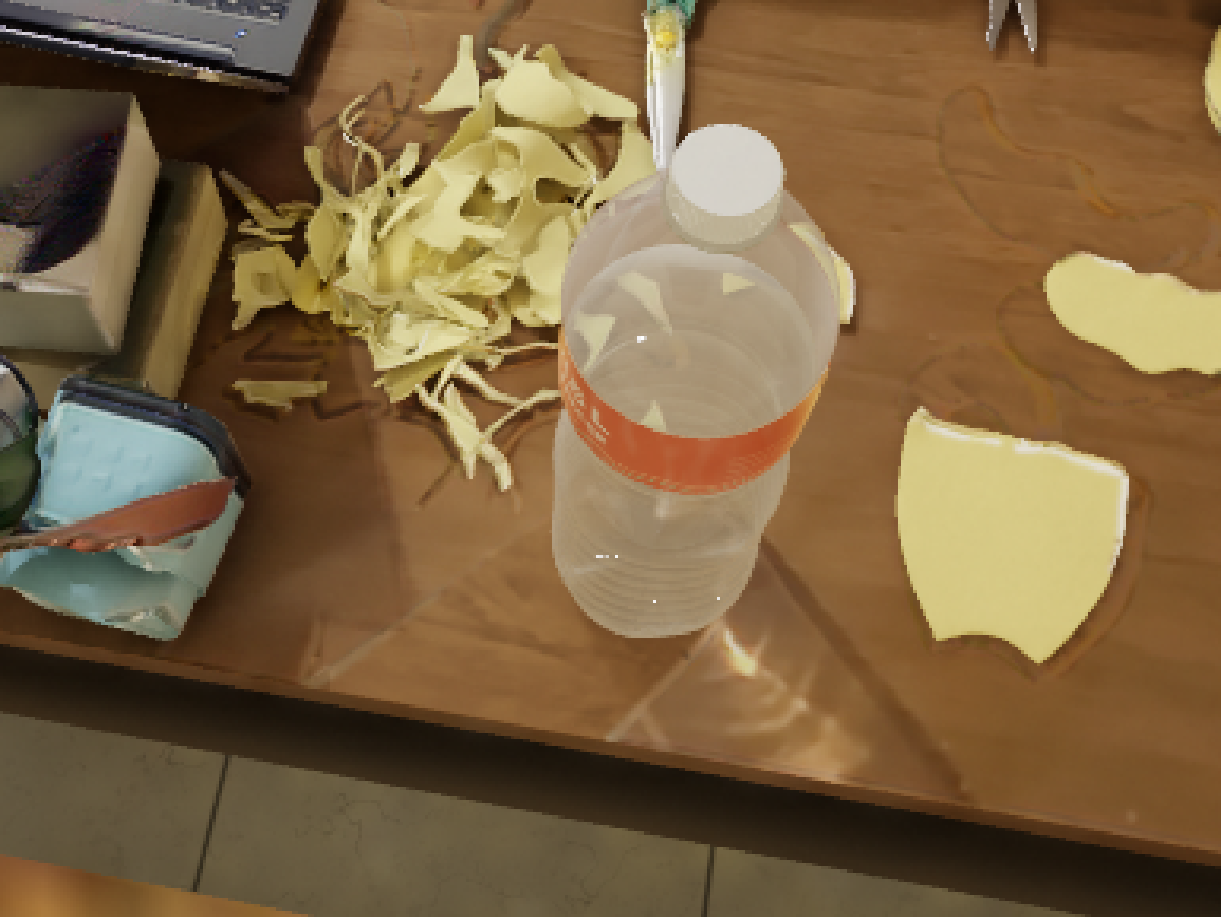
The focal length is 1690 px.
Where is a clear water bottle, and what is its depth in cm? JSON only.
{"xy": [667, 322], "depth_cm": 47.3}
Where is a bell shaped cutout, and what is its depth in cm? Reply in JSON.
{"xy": [981, 512], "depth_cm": 74.8}
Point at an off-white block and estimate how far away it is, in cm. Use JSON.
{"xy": [49, 176], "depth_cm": 72.0}
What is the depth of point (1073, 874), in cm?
91.7
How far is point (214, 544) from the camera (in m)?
0.727
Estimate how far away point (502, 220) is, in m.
0.814
